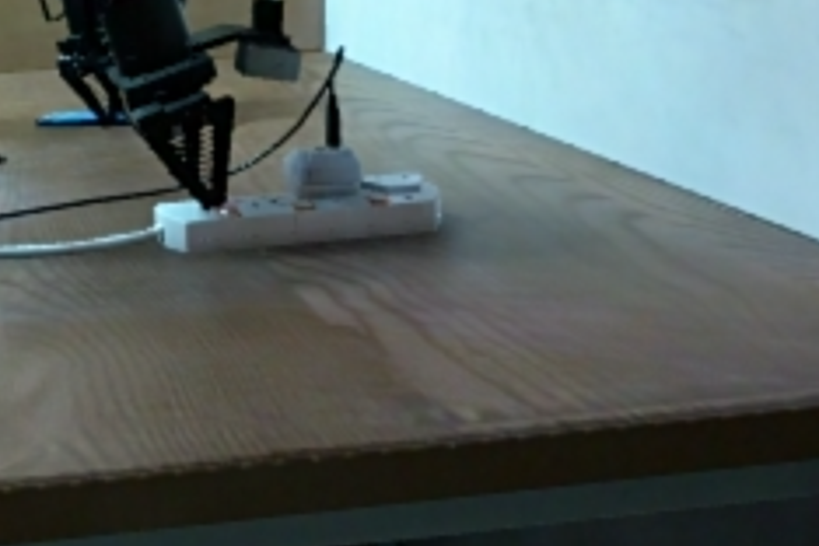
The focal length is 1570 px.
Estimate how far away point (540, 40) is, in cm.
148.5
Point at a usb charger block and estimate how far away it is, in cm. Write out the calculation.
Location: (309, 166)
Edge pixels: (283, 175), (360, 170)
Apparent size = √((360 - 283)² + (175 - 170)²) = 77 px
Real size ≈ 5.7 cm
Distance from the camera = focal length · real size / apparent size = 1570 · 5.7 / 77 = 116.2 cm
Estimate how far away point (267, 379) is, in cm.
80.0
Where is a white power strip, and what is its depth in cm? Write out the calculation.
Location: (411, 208)
Edge pixels: (157, 230), (440, 205)
Apparent size = √((440 - 157)² + (230 - 205)²) = 284 px
Real size ≈ 19.9 cm
Distance from the camera = focal length · real size / apparent size = 1570 · 19.9 / 284 = 110.0 cm
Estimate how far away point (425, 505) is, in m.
0.764
